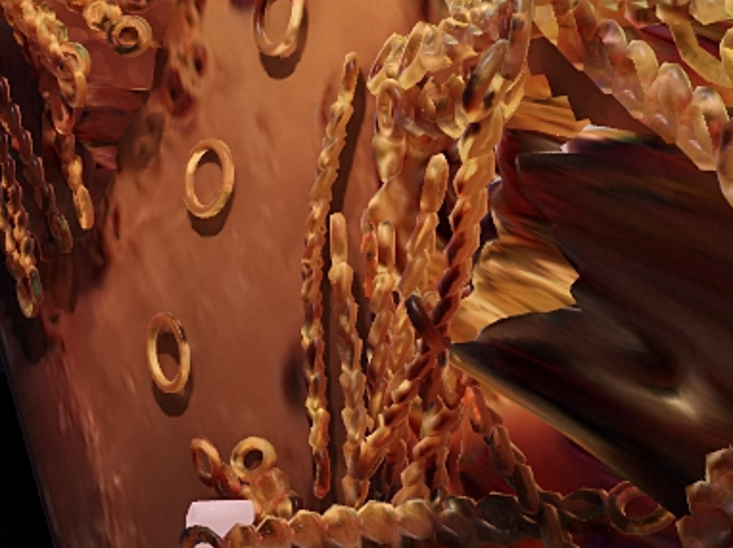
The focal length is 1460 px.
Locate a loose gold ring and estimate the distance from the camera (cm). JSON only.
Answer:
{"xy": [160, 322], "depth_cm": 53.5}

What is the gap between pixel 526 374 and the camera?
335 mm

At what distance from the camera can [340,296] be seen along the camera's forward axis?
17.66 inches

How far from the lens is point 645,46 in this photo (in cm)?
29.2

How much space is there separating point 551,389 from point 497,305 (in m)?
0.043

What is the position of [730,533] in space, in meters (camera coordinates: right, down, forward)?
(0.077, 0.055, 0.313)

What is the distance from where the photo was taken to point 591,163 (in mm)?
301

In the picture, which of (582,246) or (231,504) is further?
(231,504)

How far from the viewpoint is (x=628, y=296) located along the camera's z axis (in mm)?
318

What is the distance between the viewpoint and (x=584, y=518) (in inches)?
13.78

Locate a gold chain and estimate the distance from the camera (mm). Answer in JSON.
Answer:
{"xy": [359, 489], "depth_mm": 447}

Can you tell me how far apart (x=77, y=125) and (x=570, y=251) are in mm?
281

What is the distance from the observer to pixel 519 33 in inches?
11.83

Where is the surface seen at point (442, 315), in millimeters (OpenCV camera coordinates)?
(18, 10, 353)

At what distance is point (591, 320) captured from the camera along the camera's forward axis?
331mm

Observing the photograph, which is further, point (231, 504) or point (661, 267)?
point (231, 504)

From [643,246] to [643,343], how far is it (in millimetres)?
30

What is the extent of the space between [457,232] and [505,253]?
28 millimetres
